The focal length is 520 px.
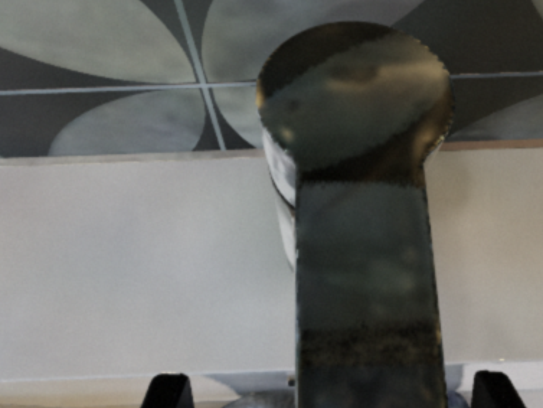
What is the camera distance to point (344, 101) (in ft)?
0.435

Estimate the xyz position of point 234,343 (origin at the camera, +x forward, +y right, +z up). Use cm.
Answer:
(25.9, -1.9, -7.0)

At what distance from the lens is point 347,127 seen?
0.421ft

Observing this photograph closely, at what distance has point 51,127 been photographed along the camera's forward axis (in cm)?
27.5

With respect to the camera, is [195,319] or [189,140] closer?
[195,319]

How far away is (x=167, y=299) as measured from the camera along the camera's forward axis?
27.0cm

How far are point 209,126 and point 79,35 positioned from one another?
81 millimetres

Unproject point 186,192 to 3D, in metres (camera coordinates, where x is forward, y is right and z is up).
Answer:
(0.293, -0.048, 0.006)

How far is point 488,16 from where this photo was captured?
20.1cm

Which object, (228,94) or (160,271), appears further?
(160,271)

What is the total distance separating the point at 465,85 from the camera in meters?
0.243

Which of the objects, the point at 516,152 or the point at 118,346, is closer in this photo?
the point at 118,346

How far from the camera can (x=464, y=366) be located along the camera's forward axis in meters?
0.256

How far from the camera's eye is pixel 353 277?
4.35 inches

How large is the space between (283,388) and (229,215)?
0.114m

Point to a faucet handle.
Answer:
[352, 129]

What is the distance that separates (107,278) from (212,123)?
9.9cm

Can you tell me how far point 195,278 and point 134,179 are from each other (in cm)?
7.0
